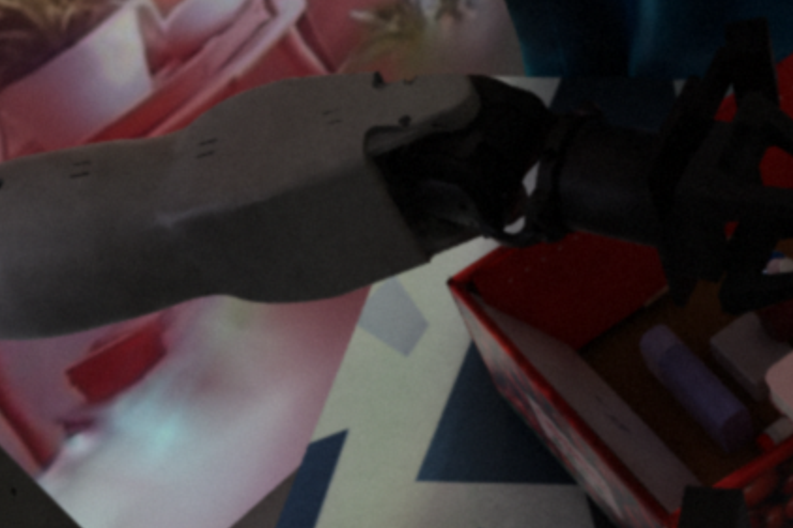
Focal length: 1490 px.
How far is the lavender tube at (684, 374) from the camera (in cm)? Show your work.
True size ~ 9.0 cm
Opposite edges: (645, 332), (747, 442)
Apparent size = sqrt((747 - 645)**2 + (442 - 332)**2) = 150 px
Depth = focal length * true size / apparent size = 1490 * 9.0 / 150 = 89.4 cm
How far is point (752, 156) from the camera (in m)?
0.691
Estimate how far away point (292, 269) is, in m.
0.804
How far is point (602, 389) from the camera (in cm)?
86.9
